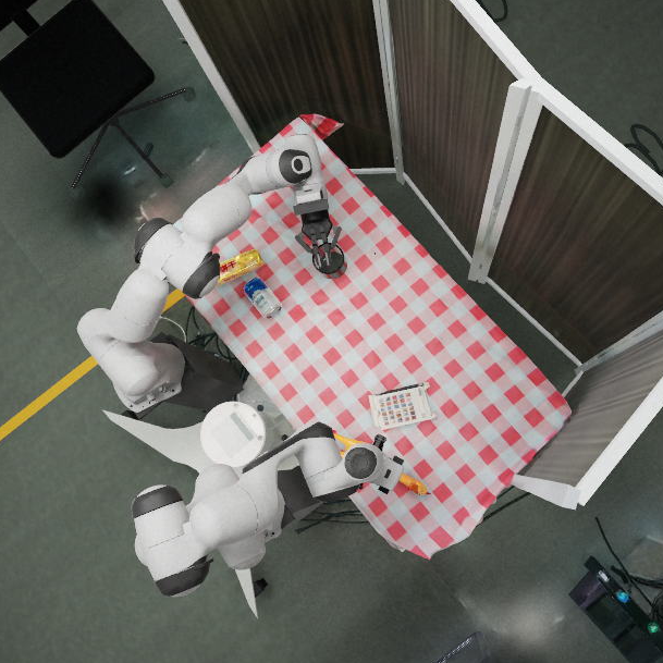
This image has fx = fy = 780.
Input: Who is nearer to the camera, pixel column 272, row 501 or the yellow snack package near column 228, row 270?
Output: Pixel column 272, row 501
Input: Tell me the distance from the viewpoint to the white card box near column 403, row 409. Report lengths in m. Roughly is fine.
Output: Roughly 2.2 m
Input: How far away does pixel column 11, row 60 sit from the point where this was shot in m? Roughly is fine.
Output: Roughly 2.8 m
Input: Checking: how far is pixel column 410, row 375 from my camera right now in m? Roughly is fine.
Output: Roughly 2.2 m
Input: How far is the white card box near column 403, row 409 away from pixel column 410, row 375 in m? Roughly is fine.
Output: Roughly 0.1 m
Input: Give the depth of pixel column 457, row 478 relative to the camera. Report lengths in m. Roughly is fine.
Output: Roughly 2.2 m
Input: Find the distance between the yellow snack package near column 228, row 270 and pixel column 377, row 407. Report lengths in m. Roughly is fine.
Output: Roughly 0.6 m
